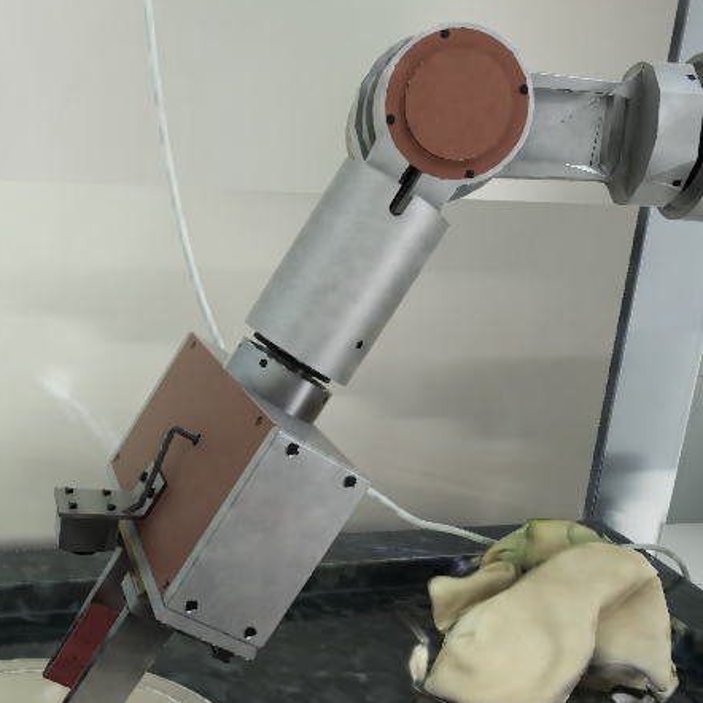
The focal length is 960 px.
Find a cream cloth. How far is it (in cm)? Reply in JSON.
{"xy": [509, 649], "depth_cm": 53.1}
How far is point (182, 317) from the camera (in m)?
0.695
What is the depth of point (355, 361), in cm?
39.4
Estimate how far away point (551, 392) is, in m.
0.815
